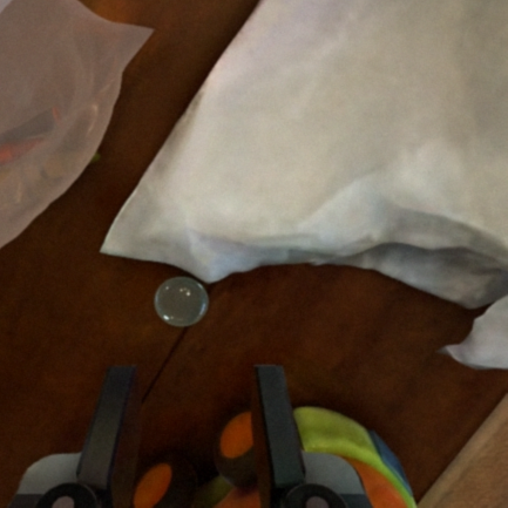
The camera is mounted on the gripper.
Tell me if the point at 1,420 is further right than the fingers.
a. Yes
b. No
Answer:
b. No
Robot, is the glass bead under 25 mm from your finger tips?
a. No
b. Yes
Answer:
a. No
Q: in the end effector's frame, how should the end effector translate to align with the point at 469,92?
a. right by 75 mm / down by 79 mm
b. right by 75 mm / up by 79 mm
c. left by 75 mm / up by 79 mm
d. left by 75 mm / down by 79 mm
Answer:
b. right by 75 mm / up by 79 mm
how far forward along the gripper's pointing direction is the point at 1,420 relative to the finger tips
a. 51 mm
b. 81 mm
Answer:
a. 51 mm
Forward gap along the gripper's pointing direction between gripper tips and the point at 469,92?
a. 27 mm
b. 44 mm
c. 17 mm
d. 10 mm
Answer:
a. 27 mm
